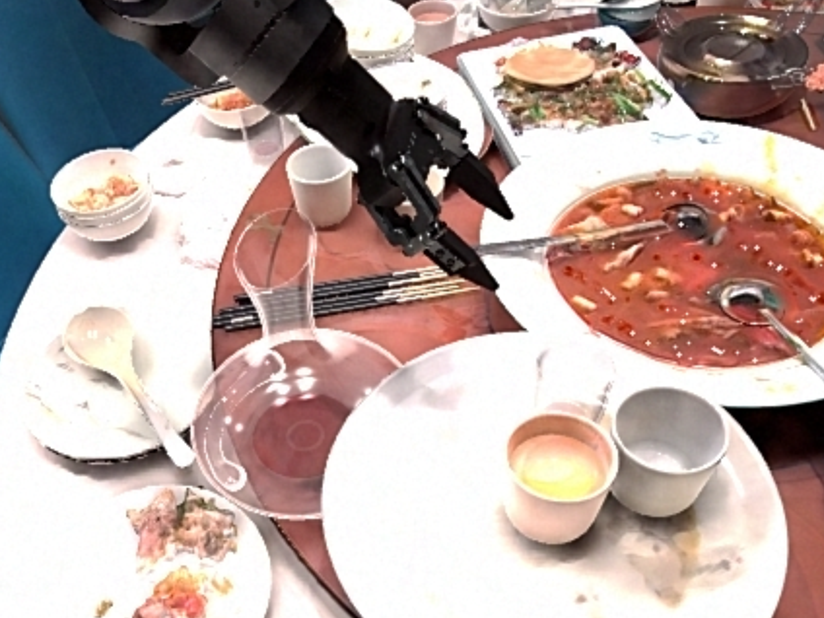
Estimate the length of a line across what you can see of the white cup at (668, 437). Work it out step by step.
Physical size ≈ 8.8 cm
Edge pixels: (668, 385), (668, 514)
Size in pixels = 514 - 385 = 129 px
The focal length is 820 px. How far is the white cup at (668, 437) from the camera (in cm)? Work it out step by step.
Distance from the camera = focal length * physical size / size in pixels = 820 * 8.8 / 129 = 55.9 cm
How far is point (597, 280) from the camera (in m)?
0.765
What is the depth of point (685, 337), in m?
0.717
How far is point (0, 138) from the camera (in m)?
1.301
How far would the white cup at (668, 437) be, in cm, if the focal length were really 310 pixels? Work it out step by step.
Distance from the camera = focal length * physical size / size in pixels = 310 * 8.8 / 129 = 21.1 cm
